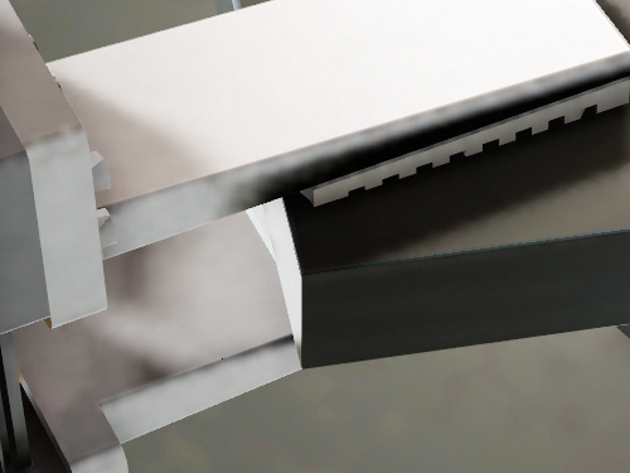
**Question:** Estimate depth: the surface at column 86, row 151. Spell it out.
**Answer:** twenty-nine centimetres

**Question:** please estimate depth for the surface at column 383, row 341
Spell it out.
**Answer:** thirty-two centimetres

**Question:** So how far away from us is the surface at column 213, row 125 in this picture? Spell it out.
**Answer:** thirty-one centimetres

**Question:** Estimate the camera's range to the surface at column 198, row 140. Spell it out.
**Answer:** thirty-one centimetres

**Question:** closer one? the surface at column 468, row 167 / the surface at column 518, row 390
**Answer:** the surface at column 468, row 167

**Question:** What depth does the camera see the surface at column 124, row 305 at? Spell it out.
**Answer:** thirty-three centimetres

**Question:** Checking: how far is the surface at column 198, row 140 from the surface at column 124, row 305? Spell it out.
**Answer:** three centimetres

